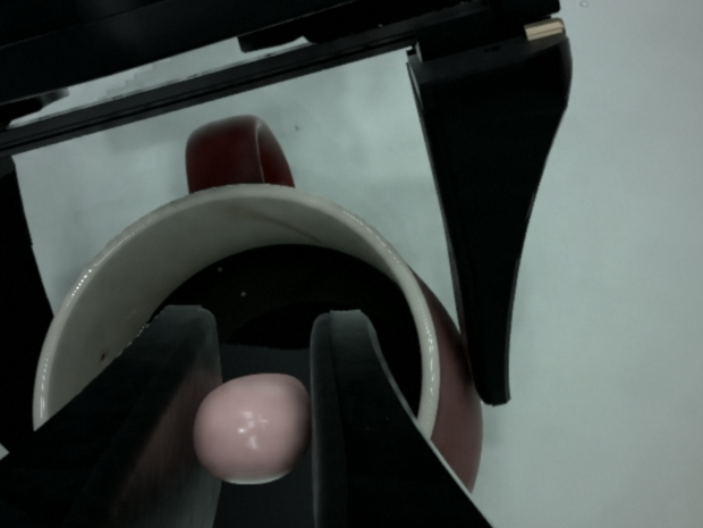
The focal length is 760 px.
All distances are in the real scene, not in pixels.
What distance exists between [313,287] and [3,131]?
0.243 feet

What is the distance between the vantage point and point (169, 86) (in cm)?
13.6

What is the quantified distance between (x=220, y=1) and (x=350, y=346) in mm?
59

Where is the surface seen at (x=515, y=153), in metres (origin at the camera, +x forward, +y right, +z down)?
(0.121, 0.026, -0.018)

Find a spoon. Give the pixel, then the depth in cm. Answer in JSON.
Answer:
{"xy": [260, 445], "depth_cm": 7.2}

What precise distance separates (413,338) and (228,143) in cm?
6.1

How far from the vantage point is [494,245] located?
13.2 centimetres

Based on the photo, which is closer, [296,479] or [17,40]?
[17,40]

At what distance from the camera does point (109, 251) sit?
0.491ft

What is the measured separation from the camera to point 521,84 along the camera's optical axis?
0.111 m

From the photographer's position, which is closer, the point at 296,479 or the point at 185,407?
the point at 185,407

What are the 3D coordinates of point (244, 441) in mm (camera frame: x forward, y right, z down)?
(72, -10, 17)

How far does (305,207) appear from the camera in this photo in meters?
0.148

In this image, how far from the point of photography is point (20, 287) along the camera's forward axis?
0.165 meters

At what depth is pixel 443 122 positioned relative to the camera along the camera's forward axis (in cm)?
11.5

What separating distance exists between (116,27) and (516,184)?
6.6cm

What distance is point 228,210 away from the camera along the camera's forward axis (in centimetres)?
15.6

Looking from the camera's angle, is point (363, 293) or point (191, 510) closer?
point (191, 510)
